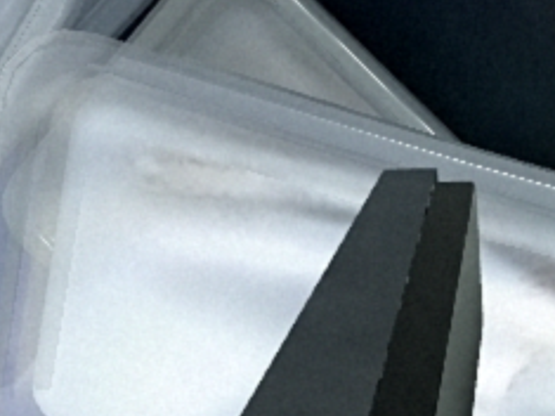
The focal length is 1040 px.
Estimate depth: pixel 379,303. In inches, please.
2.3 inches from the camera.
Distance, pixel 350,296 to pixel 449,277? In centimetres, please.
Estimated: 0.6 centimetres.
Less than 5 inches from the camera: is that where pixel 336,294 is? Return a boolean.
True
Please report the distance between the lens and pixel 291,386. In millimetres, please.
Its depth is about 52 millimetres.
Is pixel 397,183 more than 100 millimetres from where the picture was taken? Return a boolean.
False
